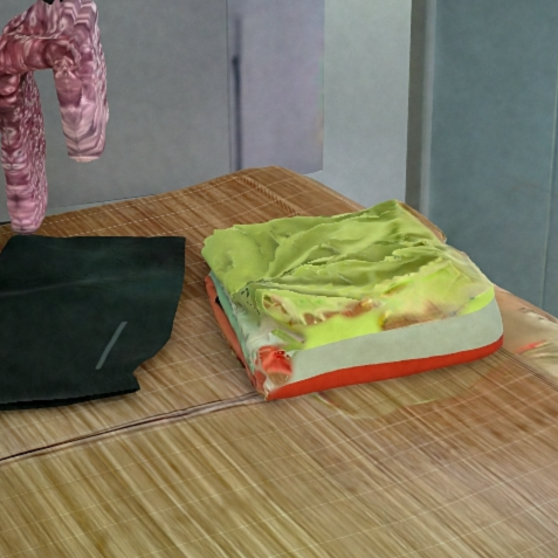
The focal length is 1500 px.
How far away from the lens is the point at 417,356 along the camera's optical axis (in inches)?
71.60

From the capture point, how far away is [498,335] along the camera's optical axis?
185.7 cm

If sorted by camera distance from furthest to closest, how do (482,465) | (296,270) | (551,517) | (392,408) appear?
1. (296,270)
2. (392,408)
3. (482,465)
4. (551,517)

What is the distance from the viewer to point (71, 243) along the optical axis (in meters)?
2.21

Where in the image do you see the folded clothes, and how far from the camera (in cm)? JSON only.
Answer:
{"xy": [417, 339], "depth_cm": 180.7}

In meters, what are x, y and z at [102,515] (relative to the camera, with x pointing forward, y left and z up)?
(1.556, 0.183, -0.245)

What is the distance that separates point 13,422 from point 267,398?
11.66 inches

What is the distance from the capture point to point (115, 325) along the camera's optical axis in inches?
76.75

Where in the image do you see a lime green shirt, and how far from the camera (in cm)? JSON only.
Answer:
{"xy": [349, 290], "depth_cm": 181.3}

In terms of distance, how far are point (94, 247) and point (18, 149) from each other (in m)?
0.42

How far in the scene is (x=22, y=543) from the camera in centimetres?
151.4

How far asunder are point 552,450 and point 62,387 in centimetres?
58.0

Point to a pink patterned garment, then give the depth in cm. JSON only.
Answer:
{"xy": [71, 59], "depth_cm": 170.4}

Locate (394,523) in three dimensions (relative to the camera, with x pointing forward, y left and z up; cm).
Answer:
(154.4, -11.9, -25.1)

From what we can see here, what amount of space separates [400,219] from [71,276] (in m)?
0.47

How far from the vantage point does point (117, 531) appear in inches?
60.21

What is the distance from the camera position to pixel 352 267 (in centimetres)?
185.7

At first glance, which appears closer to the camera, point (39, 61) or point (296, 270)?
point (39, 61)

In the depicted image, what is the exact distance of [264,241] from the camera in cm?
201.6

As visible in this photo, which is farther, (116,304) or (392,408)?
(116,304)
